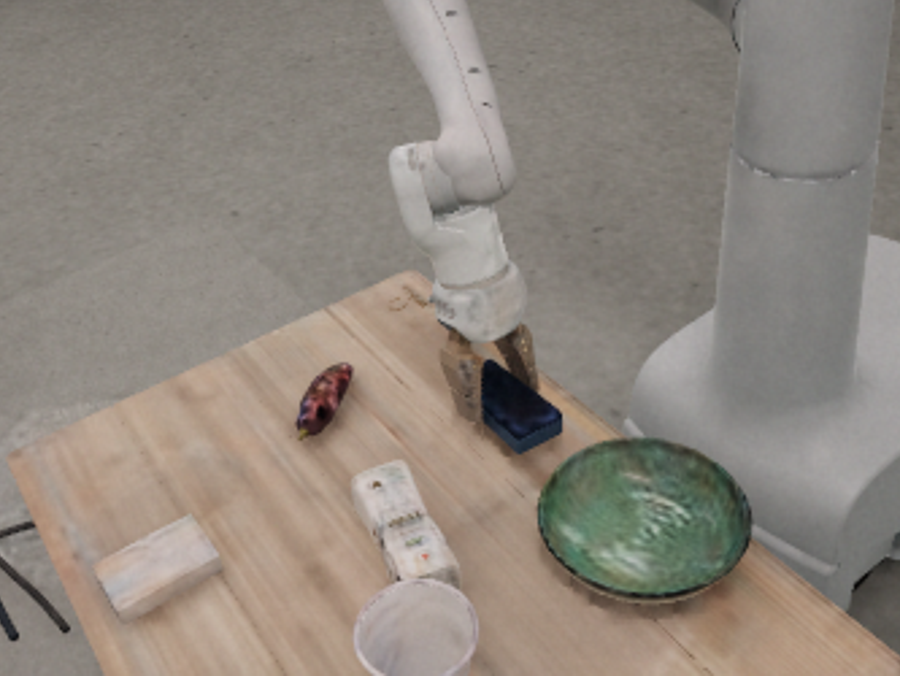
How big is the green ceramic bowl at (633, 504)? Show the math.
Physical size ≈ 20.3 cm
Opposite edges: (537, 519), (751, 519)
Size in pixels = 751 - 537 = 214 px
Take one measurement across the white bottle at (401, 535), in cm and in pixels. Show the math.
Physical size ≈ 5.8 cm
Opposite edges: (378, 547), (432, 521)
Size in pixels = sqrt((432 - 378)^2 + (547 - 521)^2) = 60 px
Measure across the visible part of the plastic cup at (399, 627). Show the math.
Physical size ≈ 10.2 cm
Opposite edges: (354, 627), (477, 627)
Size in pixels = 477 - 354 = 123 px
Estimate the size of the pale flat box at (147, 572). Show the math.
Physical size ≈ 11.5 cm
Opposite edges: (105, 597), (207, 539)
Size in pixels = sqrt((207 - 105)^2 + (597 - 539)^2) = 117 px
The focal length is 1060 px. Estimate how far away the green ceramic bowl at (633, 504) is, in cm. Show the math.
Distance from the camera = focal length * physical size / size in pixels = 1060 * 20.3 / 214 = 100.6 cm
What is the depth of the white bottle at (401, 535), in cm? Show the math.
Distance from the camera = focal length * physical size / size in pixels = 1060 * 5.8 / 60 = 102.5 cm
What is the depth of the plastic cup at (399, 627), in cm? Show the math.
Distance from the camera = focal length * physical size / size in pixels = 1060 * 10.2 / 123 = 87.9 cm
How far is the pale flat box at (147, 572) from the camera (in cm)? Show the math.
Distance from the camera = focal length * physical size / size in pixels = 1060 * 11.5 / 117 = 104.2 cm
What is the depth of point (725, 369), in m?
1.36
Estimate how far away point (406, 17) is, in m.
1.15
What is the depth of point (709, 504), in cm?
107.6
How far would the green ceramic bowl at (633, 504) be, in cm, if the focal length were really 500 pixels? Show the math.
Distance from the camera = focal length * physical size / size in pixels = 500 * 20.3 / 214 = 47.4 cm
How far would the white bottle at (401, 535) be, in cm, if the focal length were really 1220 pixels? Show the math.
Distance from the camera = focal length * physical size / size in pixels = 1220 * 5.8 / 60 = 117.9 cm
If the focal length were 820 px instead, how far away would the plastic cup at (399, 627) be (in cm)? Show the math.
Distance from the camera = focal length * physical size / size in pixels = 820 * 10.2 / 123 = 68.0 cm
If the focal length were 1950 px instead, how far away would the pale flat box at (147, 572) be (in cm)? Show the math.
Distance from the camera = focal length * physical size / size in pixels = 1950 * 11.5 / 117 = 191.7 cm
